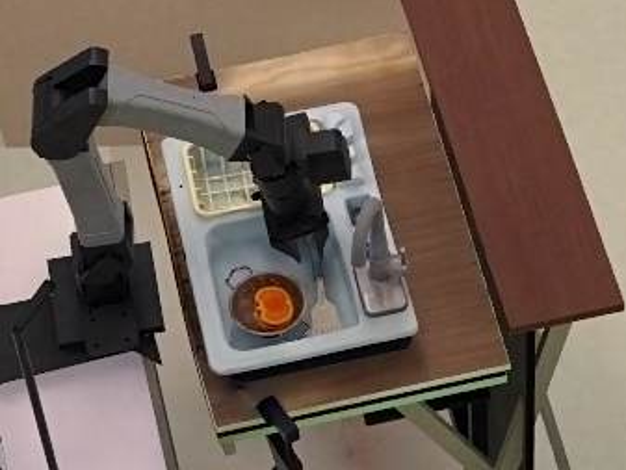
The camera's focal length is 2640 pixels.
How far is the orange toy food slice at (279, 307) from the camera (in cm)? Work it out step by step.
Actual size ≈ 4.7 cm
Edge pixels: (256, 307), (293, 307)
Size in pixels = 293 − 256 = 37 px
Distance from the camera = focal length × actual size ÷ size in pixels = 2640 × 4.7 ÷ 37 = 335.4 cm
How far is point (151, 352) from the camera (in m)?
3.474
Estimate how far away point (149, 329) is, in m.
3.480
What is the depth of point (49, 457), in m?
3.317
